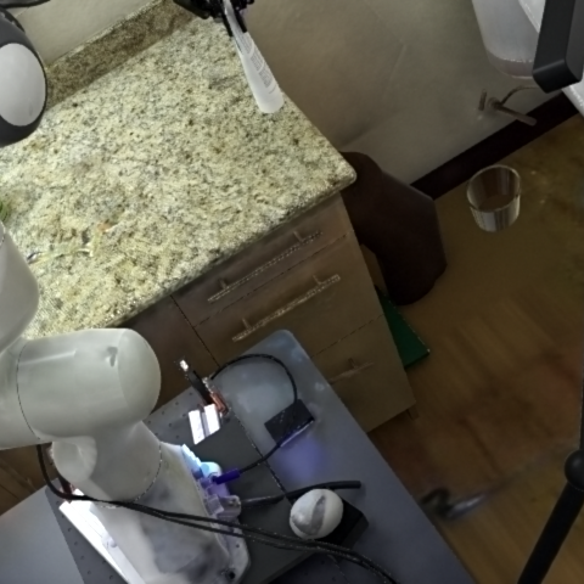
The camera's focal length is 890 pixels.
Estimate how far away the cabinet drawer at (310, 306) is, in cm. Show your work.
Physical size ≈ 31.0 cm
Edges: (217, 363), (368, 271)
Size in pixels = √((368 − 217)² + (363 − 271)²) = 177 px
Depth = focal length × physical size / size in pixels = 890 × 31.0 / 177 = 155.9 cm
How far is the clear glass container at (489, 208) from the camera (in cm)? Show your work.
Physical size ≈ 15.5 cm
Edges: (483, 169), (510, 225)
Size in pixels = √((510 − 483)² + (225 − 169)²) = 62 px
Depth = focal length × physical size / size in pixels = 890 × 15.5 / 62 = 222.5 cm
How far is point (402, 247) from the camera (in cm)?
203.4
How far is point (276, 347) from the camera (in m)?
1.34
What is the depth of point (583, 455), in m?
0.80
